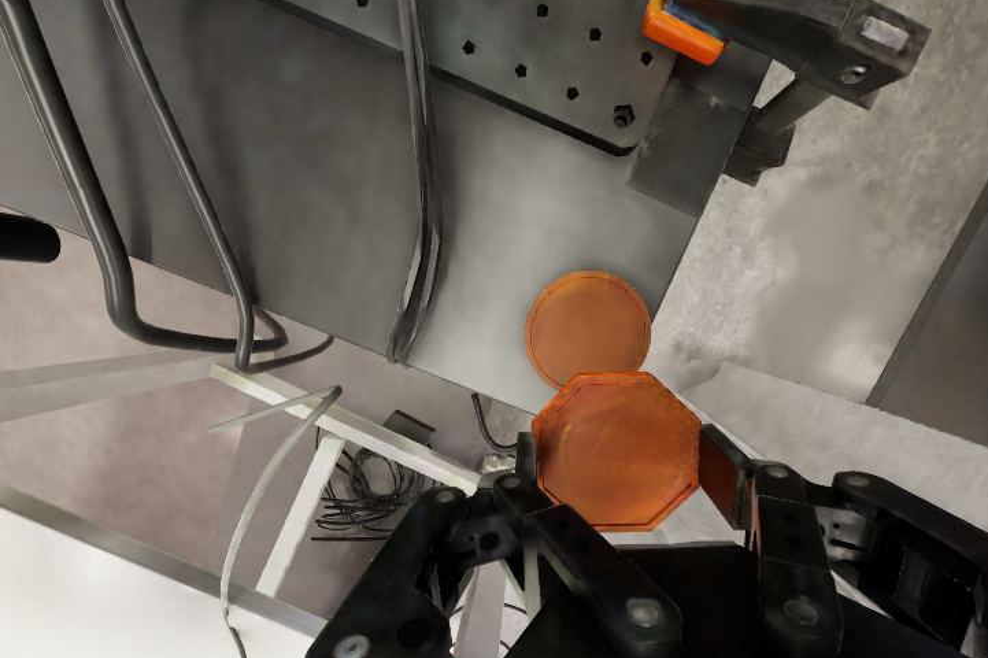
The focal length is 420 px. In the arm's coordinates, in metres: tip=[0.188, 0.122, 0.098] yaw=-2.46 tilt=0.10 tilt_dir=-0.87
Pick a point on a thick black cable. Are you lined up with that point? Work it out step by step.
Thick black cable: at (93, 222)
Going straight down, the gripper lands at: (590, 408)
Gap right in the image ≈ -0.228 m
Gap up in the image ≈ 0.103 m
Image right, in the arm's axes = (cos(yaw), sin(yaw)) = (cos(-2.46), sin(-2.46)) = (-0.777, -0.630)
Image up, in the arm's axes = (-sin(yaw), cos(yaw)) = (0.630, -0.777)
Move = gap right * image right + gap up * image up = -0.228 * (-0.777, -0.630) + 0.103 * (0.630, -0.777) = (0.242, 0.064) m
Goal = tip + move = (0.188, 0.122) + (0.242, 0.064) = (0.430, 0.186) m
Length of the move = sqrt(0.242^2 + 0.064^2) = 0.250 m
Lined up (within 0.02 m)? 0.250 >= 0.02, so no
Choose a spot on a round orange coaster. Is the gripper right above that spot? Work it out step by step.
Round orange coaster: at (576, 335)
Going straight down, the gripper lands at: (590, 408)
Gap right in the image ≈ -0.007 m
Gap up in the image ≈ 0.040 m
Image right, in the arm's axes = (cos(yaw), sin(yaw)) = (cos(-2.46), sin(-2.46)) = (-0.777, -0.630)
Image up, in the arm's axes = (-sin(yaw), cos(yaw)) = (0.630, -0.777)
Move = gap right * image right + gap up * image up = -0.007 * (-0.777, -0.630) + 0.040 * (0.630, -0.777) = (0.031, -0.027) m
Goal = tip + move = (0.188, 0.122) + (0.031, -0.027) = (0.219, 0.095) m
Length of the move = sqrt(0.031^2 + (-0.027)^2) = 0.041 m
Lined up (within 0.02 m)? 0.041 >= 0.02, so no
